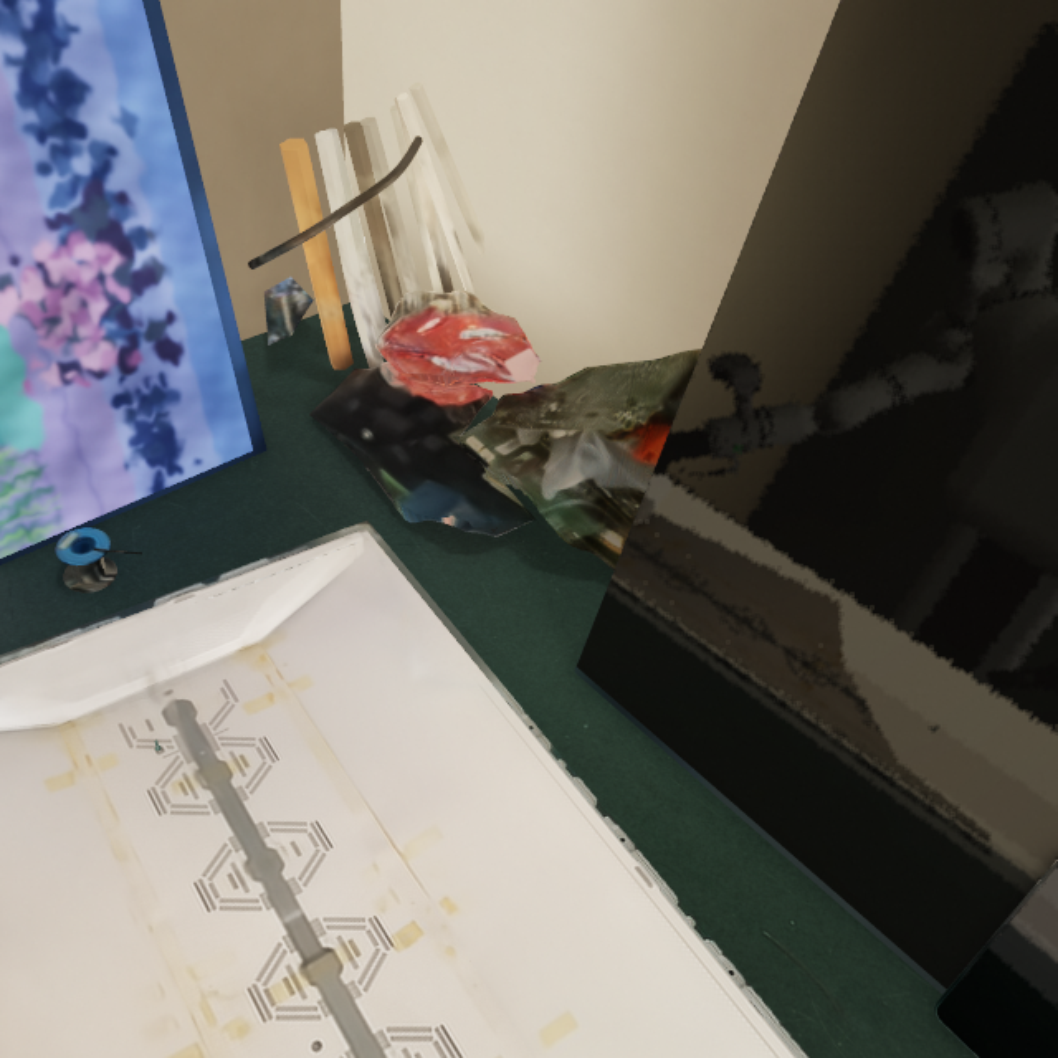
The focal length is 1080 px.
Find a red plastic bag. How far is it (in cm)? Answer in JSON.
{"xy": [432, 333], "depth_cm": 102.5}
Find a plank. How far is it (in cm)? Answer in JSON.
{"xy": [311, 248], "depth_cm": 104.8}
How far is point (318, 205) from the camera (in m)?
1.023
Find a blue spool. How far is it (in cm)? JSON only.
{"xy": [83, 557], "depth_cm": 91.2}
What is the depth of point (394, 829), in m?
0.759
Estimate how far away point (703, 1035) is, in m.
0.649
